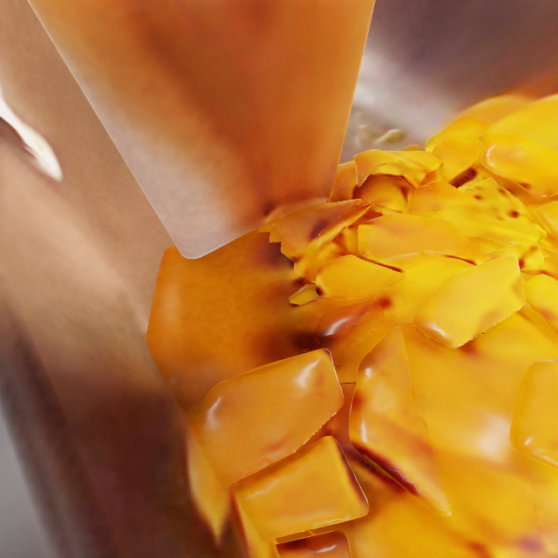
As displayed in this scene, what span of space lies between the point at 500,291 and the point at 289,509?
9.9 cm

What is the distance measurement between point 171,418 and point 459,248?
0.161 meters

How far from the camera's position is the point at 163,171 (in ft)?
0.430

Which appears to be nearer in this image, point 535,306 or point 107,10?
point 107,10

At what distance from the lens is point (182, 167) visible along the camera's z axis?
13.4 cm

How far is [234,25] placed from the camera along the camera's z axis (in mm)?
103

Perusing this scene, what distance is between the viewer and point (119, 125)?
0.362ft

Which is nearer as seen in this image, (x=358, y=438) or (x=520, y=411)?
(x=520, y=411)

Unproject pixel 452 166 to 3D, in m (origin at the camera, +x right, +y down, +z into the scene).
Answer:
(0.118, -0.077, 0.240)

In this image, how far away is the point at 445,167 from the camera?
241 mm

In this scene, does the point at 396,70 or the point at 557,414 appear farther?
the point at 396,70

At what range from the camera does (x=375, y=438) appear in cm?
10.7

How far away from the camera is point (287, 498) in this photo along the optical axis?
102 millimetres

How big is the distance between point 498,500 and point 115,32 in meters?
0.156

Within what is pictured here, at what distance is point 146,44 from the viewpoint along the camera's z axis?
0.095 metres

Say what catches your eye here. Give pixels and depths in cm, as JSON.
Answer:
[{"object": "orange-yellow food chunk", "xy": [281, 505], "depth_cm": 10.2}]

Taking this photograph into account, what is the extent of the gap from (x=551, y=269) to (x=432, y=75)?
178 mm

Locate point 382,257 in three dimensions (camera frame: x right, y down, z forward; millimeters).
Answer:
(54, -11, 183)
